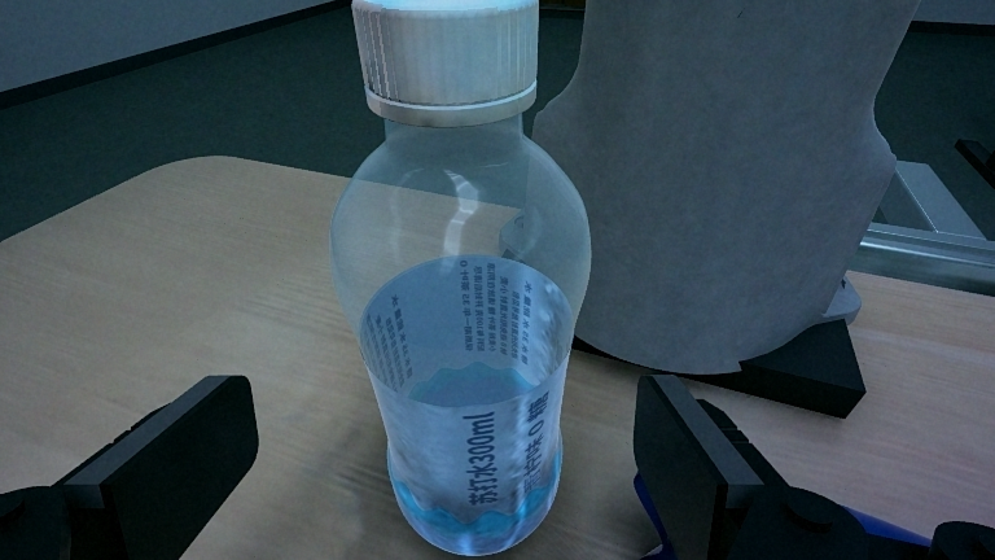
the move, not forward, that aims the claw at point 726,104?
a. 0.084 m left, 0.071 m up b. 0.084 m right, 0.071 m up c. 0.084 m right, 0.071 m down d. 0.084 m left, 0.071 m down
b.
the move, not forward, that aims the claw at point 336,547?
a. 0.045 m right, 0.078 m down b. 0.045 m left, 0.078 m down c. 0.045 m right, 0.078 m up d. 0.045 m left, 0.078 m up
b.
how far forward along the approach axis is point 336,547 relative to the finger tips
a. 0.036 m b. 0.015 m c. 0.056 m d. 0.023 m
a.
Guess how far point 726,104 is from the lens.
a. 0.053 m b. 0.074 m c. 0.147 m d. 0.105 m
c.
how far is point 866,381 in front of gripper along the direction its pointing
a. 0.100 m b. 0.291 m c. 0.204 m d. 0.143 m
a.
Left or right: where is point 866,381 relative to the jaws?
a. left b. right
b.
